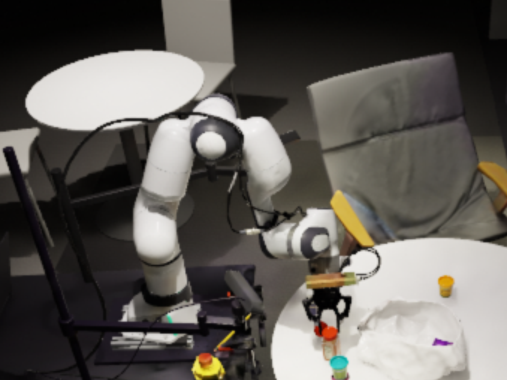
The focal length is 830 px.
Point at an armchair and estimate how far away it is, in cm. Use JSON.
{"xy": [406, 121], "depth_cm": 348.5}
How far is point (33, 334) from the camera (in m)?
2.454
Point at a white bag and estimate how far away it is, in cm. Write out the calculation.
Pixel: (398, 352)
Edges: (360, 338), (465, 338)
Size in pixels = 465 - 360 = 105 px
Physical size ≈ 29.4 cm
Depth = focal length * physical size / size in pixels = 830 * 29.4 / 105 = 232.4 cm
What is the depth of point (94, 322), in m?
2.066
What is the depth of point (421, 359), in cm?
225.9
